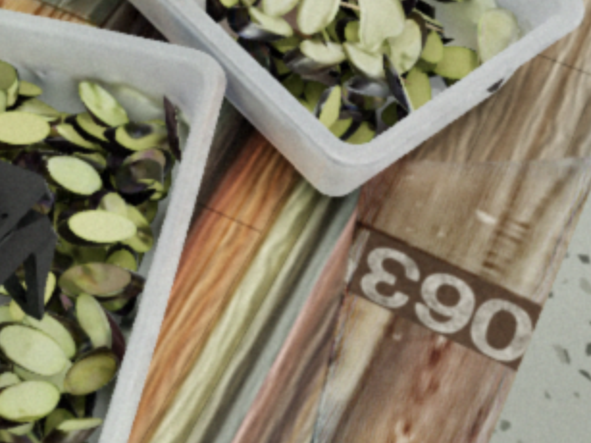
Input: The spot at pixel (10, 37) closer than the eggplant slice @ (31, 357)? True or false?
Output: false
Input: Find the distance between the spot at pixel (322, 64) and the camera. Tell me briefly.
Output: Maybe 713 millimeters.
Input: How far does the spot at pixel (124, 291) lie from the point of view of this shot? Tell me briefly.
Output: The spot at pixel (124, 291) sits about 590 millimeters away.
Input: The spot at pixel (470, 8) — depth? Tell me briefly.
Output: It's roughly 793 millimeters from the lens.
Input: Report the depth difference of the spot at pixel (106, 81) with respect to the spot at pixel (27, 183). Tell me briefly.
Output: It's 196 millimeters farther away.
